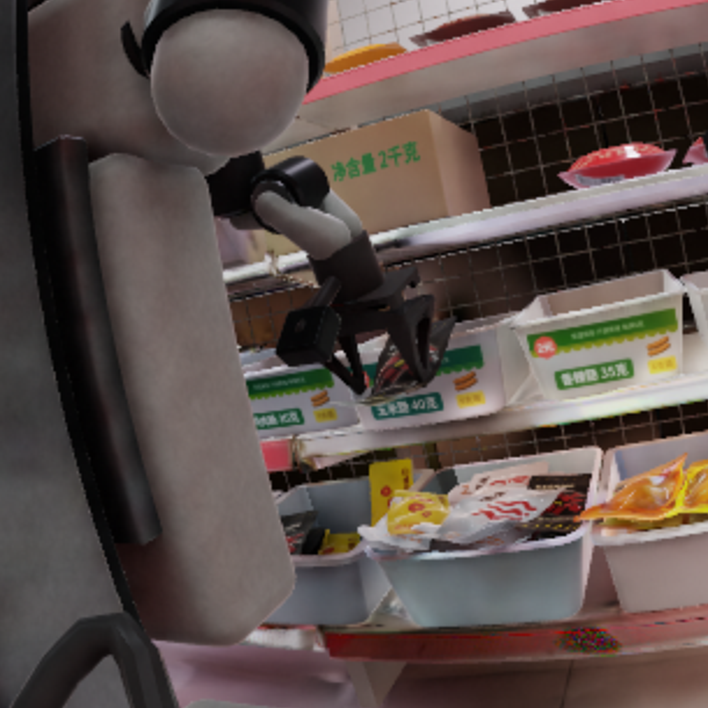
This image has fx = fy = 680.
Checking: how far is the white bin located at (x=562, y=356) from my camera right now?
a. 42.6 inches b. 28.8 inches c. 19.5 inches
b.
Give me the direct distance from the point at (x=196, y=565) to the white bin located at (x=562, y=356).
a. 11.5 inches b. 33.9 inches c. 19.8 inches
c.
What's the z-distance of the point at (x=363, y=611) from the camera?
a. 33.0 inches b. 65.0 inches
a.
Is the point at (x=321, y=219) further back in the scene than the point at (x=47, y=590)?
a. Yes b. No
a.
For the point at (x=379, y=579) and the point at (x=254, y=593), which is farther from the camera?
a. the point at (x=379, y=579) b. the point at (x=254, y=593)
a.
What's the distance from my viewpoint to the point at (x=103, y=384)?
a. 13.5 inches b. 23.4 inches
a.
